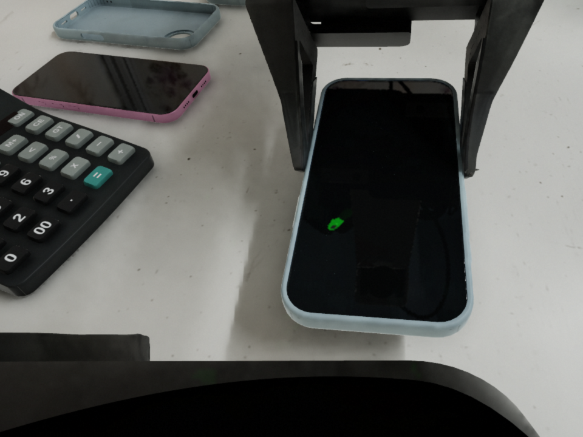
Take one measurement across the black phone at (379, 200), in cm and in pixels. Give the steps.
Real span ≈ 7.0 cm
Endpoints: (303, 200), (460, 202)
Span in the image = √((460 − 303)² + (202 − 200)²) = 157 px
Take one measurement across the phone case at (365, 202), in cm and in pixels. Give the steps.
Real span ≈ 7.5 cm
Endpoints: (298, 197), (468, 210)
Span in the image = √((468 − 298)² + (210 − 197)²) = 170 px
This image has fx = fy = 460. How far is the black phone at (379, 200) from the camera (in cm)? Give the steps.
Depth = focal length × real span / span in the image = 460 × 7.0 / 157 = 20.5 cm
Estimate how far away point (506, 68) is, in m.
0.19
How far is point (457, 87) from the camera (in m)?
0.35
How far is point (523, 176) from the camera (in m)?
0.28
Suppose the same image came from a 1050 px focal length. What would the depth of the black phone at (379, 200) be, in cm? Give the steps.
Depth = focal length × real span / span in the image = 1050 × 7.0 / 157 = 46.8 cm
